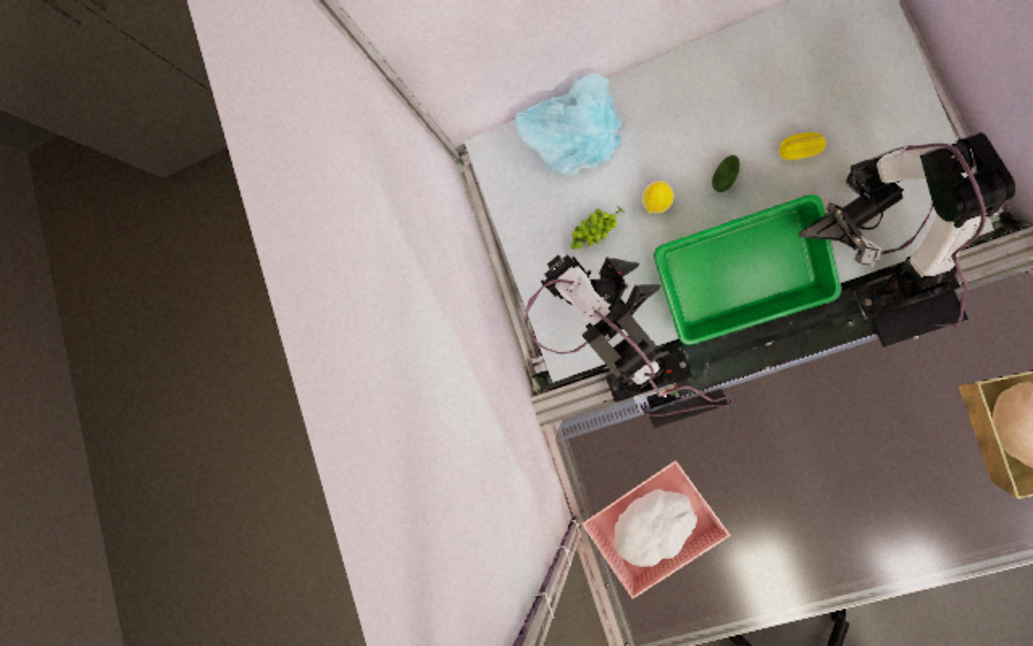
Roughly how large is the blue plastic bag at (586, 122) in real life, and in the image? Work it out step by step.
True size ≈ 22.8 cm
Opposite edges: (537, 151), (614, 107)
Apparent size = √((614 − 537)² + (151 − 107)²) = 89 px
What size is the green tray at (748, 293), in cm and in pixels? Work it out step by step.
True size ≈ 38.1 cm
Opposite edges: (665, 295), (831, 244)
Apparent size = √((831 − 665)² + (295 − 244)²) = 174 px
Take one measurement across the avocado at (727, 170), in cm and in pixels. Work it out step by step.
True size ≈ 10.0 cm
Opposite edges: (717, 191), (735, 155)
Apparent size = √((735 − 717)² + (191 − 155)²) = 40 px
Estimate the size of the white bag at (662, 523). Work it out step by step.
True size ≈ 20.0 cm
Opposite edges: (615, 548), (692, 509)
Apparent size = √((692 − 615)² + (548 − 509)²) = 86 px
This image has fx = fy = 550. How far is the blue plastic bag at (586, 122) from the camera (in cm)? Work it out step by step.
Depth = focal length × true size ÷ apparent size = 550 × 22.8 ÷ 89 = 140.9 cm
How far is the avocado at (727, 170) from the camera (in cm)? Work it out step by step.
Depth = focal length × true size ÷ apparent size = 550 × 10.0 ÷ 40 = 137.5 cm
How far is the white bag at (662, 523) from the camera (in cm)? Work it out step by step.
Depth = focal length × true size ÷ apparent size = 550 × 20.0 ÷ 86 = 127.9 cm
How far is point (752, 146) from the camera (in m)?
1.400
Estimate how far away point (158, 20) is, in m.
1.870
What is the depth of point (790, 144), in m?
1.330
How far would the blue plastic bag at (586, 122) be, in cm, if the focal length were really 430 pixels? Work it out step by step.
Depth = focal length × true size ÷ apparent size = 430 × 22.8 ÷ 89 = 110.2 cm
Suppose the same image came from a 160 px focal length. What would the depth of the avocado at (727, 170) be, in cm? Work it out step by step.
Depth = focal length × true size ÷ apparent size = 160 × 10.0 ÷ 40 = 40.0 cm
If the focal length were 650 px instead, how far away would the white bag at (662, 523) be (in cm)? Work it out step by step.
Depth = focal length × true size ÷ apparent size = 650 × 20.0 ÷ 86 = 151.2 cm
